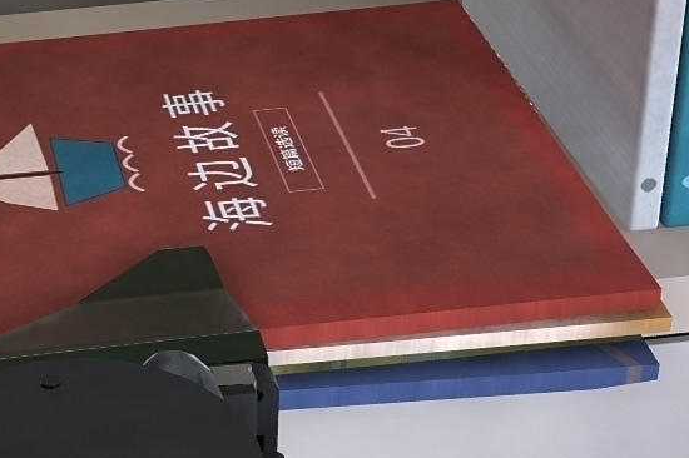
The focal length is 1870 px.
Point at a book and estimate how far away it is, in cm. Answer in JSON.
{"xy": [486, 339], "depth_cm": 45.6}
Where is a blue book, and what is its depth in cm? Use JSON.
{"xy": [634, 361], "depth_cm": 46.0}
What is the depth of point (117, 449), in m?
0.276
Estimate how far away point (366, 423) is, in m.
0.523
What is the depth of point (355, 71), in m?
0.558
